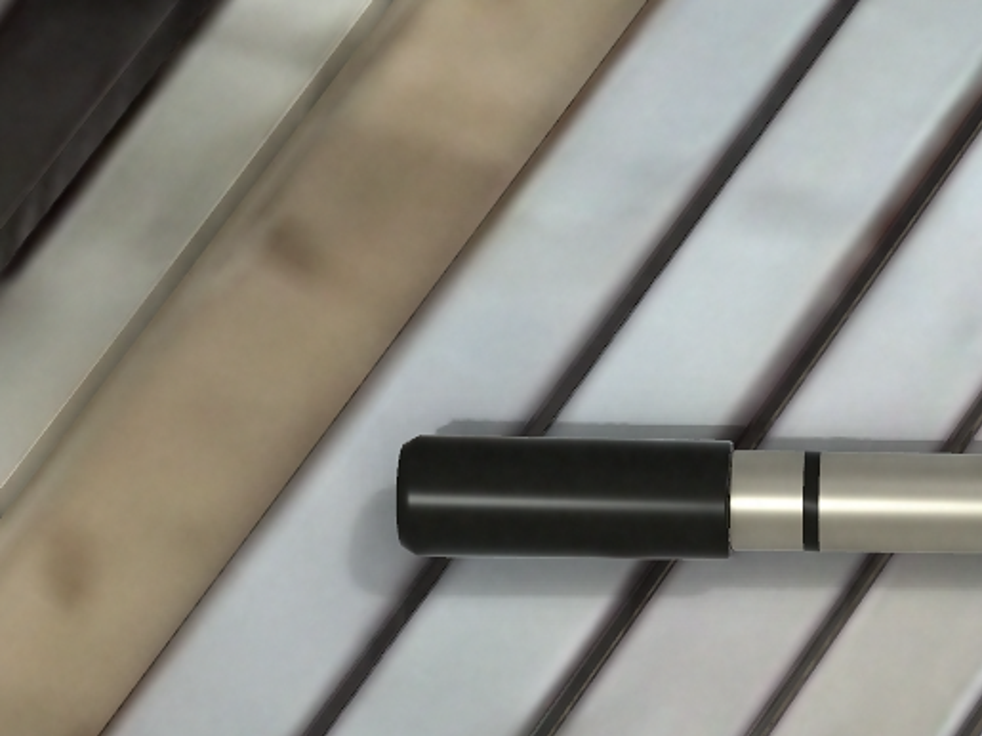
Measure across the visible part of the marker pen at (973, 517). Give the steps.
Real span: about 1.2 cm
Edge pixels: (973, 552), (975, 454)
Span in the image = sqrt((975 - 973)^2 + (552 - 454)^2) = 98 px
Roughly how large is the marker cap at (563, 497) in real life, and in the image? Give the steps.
Real span: about 4.1 cm
Edge pixels: (397, 495), (728, 500)
Span in the image = sqrt((728 - 397)^2 + (500 - 495)^2) = 331 px
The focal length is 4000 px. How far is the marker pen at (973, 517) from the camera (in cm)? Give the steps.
Depth = focal length * real span / span in the image = 4000 * 1.2 / 98 = 49.0 cm
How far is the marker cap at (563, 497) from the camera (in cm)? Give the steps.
Depth = focal length * real span / span in the image = 4000 * 4.1 / 331 = 49.5 cm
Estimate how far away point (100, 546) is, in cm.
51.5
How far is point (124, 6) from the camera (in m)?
0.536
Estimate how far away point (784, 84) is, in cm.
52.8
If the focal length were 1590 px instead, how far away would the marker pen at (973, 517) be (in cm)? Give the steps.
Depth = focal length * real span / span in the image = 1590 * 1.2 / 98 = 19.5 cm
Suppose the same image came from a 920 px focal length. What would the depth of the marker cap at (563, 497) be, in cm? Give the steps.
Depth = focal length * real span / span in the image = 920 * 4.1 / 331 = 11.4 cm
